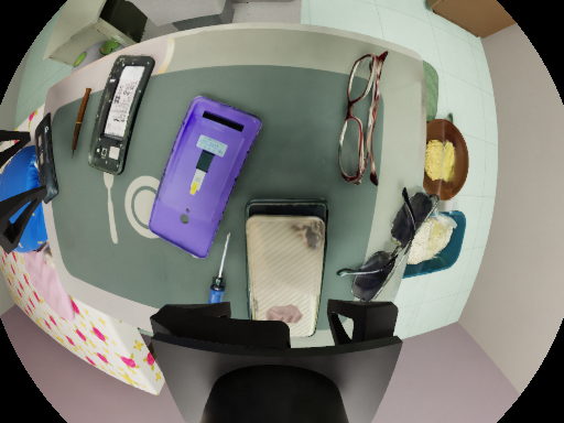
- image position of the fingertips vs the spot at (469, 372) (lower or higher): higher
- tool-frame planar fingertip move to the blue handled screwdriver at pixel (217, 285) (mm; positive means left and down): 65, -5
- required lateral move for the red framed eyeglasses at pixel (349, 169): right
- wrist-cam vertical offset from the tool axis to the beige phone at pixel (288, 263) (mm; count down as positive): -35
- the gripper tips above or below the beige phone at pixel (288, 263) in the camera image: below
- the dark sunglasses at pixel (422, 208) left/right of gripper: right
